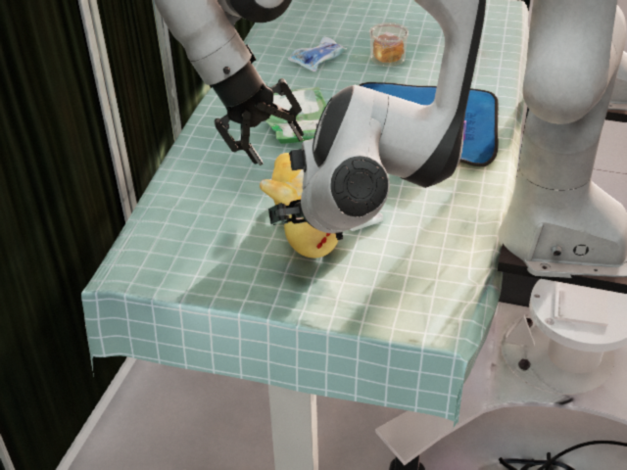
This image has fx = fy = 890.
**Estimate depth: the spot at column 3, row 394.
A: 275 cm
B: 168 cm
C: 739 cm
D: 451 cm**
B

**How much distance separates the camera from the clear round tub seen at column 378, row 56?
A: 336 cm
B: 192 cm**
B

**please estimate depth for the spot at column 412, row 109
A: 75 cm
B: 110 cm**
B

